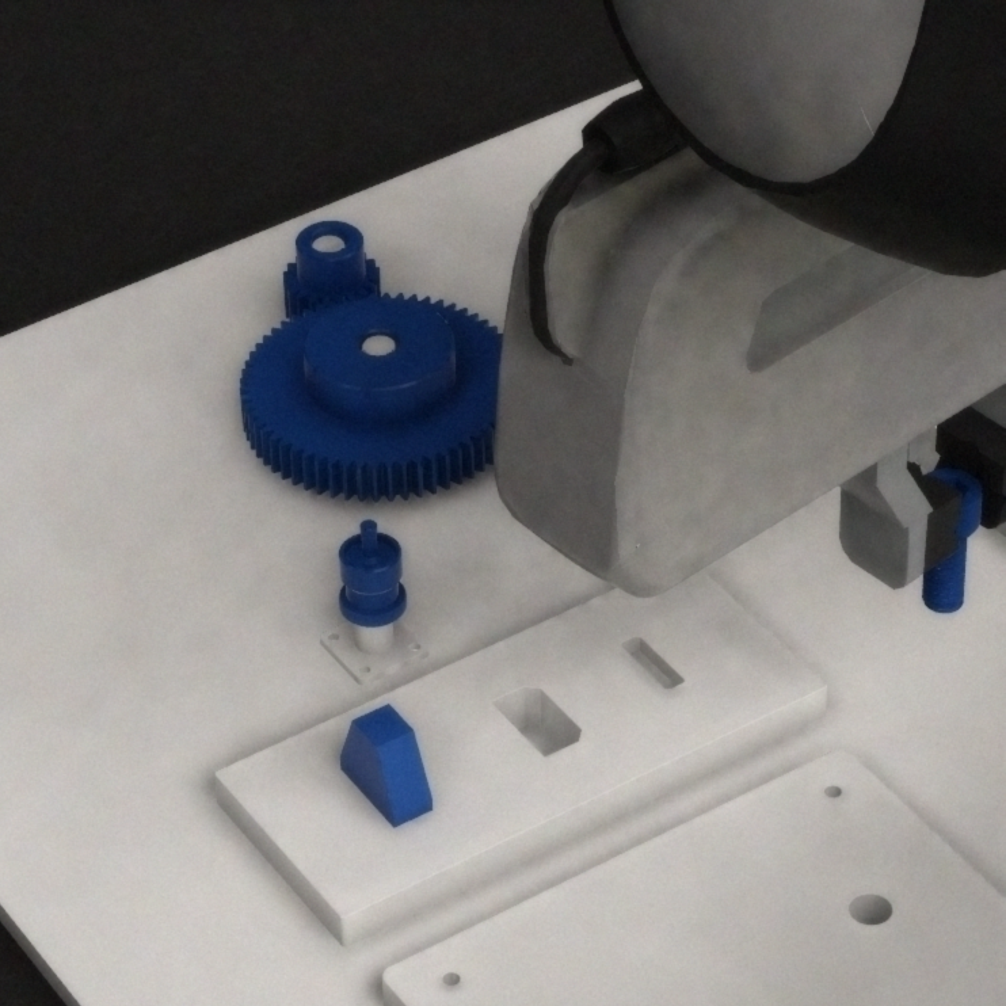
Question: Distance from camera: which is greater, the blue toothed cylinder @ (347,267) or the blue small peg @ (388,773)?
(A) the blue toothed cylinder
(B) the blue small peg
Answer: A

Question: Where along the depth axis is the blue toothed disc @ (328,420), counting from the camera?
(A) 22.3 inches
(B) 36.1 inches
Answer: B

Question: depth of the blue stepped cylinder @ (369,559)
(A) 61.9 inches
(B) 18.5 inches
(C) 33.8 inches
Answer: C

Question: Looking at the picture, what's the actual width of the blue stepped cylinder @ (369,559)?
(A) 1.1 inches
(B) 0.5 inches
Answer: B

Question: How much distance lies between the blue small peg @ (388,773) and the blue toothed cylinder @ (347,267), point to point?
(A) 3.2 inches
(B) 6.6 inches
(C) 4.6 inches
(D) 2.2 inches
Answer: B

